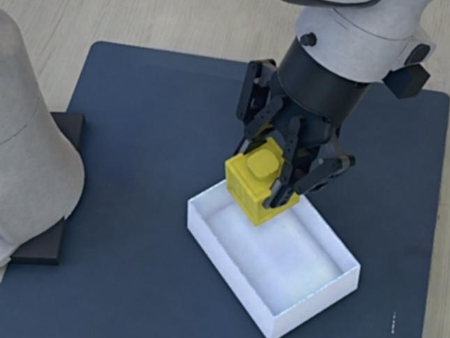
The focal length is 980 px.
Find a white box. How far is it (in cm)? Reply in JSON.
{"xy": [275, 253], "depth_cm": 95.0}
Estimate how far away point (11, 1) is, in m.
1.14
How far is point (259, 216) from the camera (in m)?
0.92
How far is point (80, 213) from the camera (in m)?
0.98
